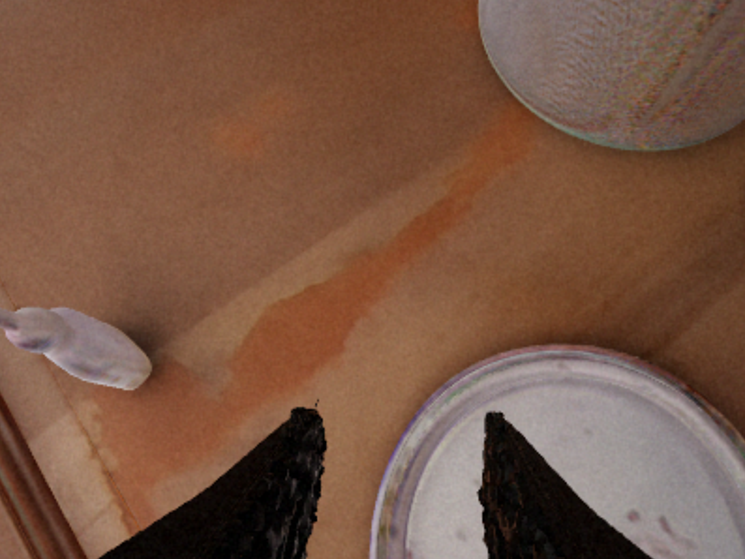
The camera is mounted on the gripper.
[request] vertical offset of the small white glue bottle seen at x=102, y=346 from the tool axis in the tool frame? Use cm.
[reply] 3.8 down
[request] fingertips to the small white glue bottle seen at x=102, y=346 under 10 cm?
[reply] No.
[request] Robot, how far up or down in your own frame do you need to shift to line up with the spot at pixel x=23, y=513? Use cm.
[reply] 11.2 down
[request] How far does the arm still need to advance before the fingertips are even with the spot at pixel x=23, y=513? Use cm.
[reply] 5.7
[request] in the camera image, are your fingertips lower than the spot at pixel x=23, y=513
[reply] No.
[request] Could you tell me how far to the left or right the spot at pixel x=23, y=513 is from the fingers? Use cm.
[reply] 17.0 left
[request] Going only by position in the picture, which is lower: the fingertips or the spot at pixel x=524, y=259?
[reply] The fingertips.
